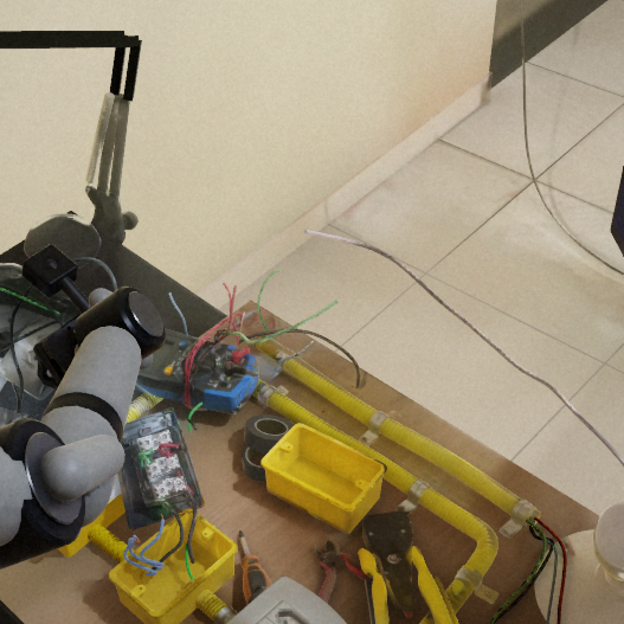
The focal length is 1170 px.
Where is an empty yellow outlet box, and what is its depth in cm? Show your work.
Position in the image: (297, 470)
Opposite edges: (270, 450), (375, 503)
Size in pixels = √((375 − 270)² + (503 − 450)²) = 118 px
Physical size ≈ 11.5 cm
Distance = focal length × physical size ÷ size in pixels = 1170 × 11.5 ÷ 118 = 114.0 cm
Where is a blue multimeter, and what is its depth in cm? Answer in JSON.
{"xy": [218, 385], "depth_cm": 122.6}
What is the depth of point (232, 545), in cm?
108.9
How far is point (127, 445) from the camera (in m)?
1.152
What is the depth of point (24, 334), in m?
1.291
